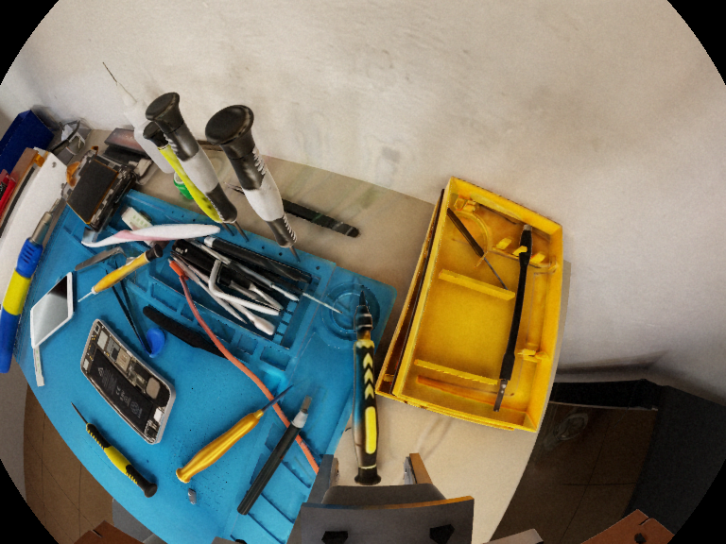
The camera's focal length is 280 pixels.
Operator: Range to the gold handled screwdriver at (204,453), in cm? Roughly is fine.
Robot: 15 cm.
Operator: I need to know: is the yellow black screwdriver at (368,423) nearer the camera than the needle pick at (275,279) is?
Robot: Yes.
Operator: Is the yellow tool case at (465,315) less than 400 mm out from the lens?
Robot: Yes.
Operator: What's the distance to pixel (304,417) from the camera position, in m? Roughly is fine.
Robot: 0.16 m.
